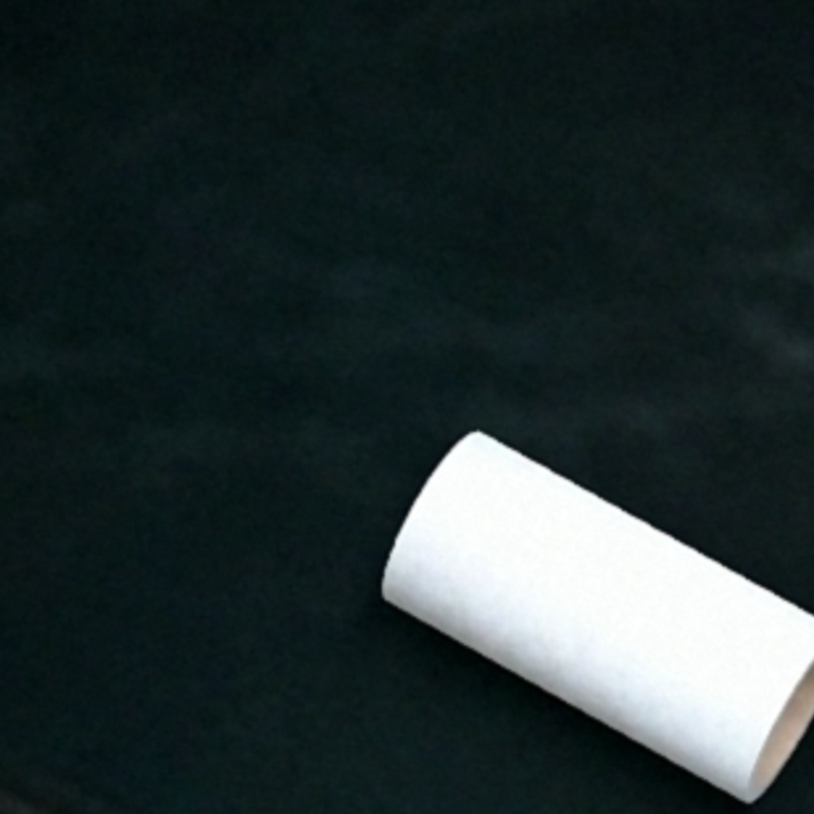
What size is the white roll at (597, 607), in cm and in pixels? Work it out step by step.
True span ~ 10.9 cm
Edge pixels: (413, 505), (808, 725)
Span in pixels = sqrt((808 - 413)**2 + (725 - 505)**2) = 452 px
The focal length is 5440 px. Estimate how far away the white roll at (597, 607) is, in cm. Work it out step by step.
Distance from the camera = focal length * true span / span in pixels = 5440 * 10.9 / 452 = 131.2 cm
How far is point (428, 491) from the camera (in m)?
1.27
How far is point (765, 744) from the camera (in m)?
1.25
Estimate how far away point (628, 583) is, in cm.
126.0
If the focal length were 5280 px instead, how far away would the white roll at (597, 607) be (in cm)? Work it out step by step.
Distance from the camera = focal length * true span / span in pixels = 5280 * 10.9 / 452 = 127.3 cm
